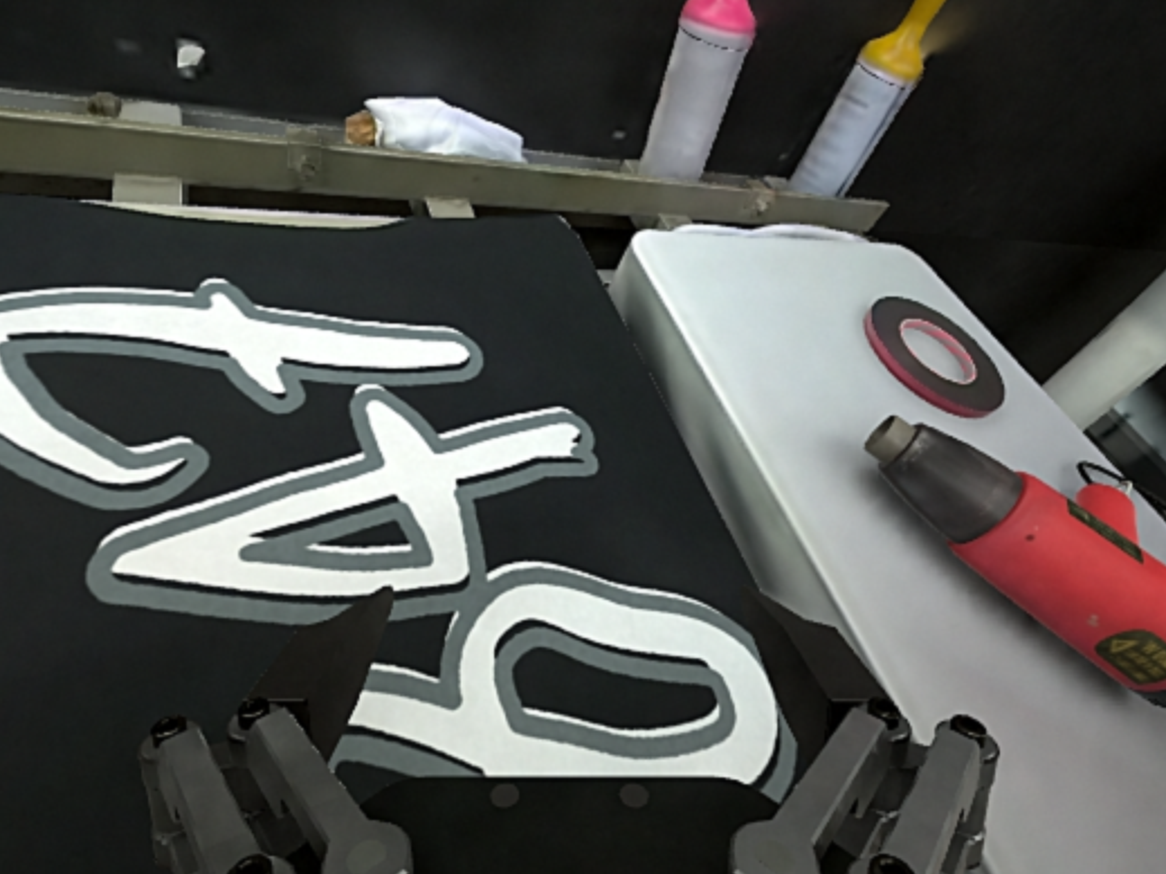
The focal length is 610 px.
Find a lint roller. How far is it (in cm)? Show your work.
Position in the image: (852, 115)
Edge pixels: (862, 49), (919, 80)
Span in pixels = √((919 - 862)² + (80 - 49)²) = 65 px
True span ≈ 6.7 cm
Distance = focal length × true span / span in pixels = 610 × 6.7 / 65 = 62.9 cm
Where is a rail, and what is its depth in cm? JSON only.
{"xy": [246, 167], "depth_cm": 44.4}
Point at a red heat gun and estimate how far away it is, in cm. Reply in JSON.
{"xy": [969, 502], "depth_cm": 38.4}
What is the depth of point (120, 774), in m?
0.216
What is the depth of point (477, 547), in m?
0.313
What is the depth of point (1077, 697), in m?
0.382
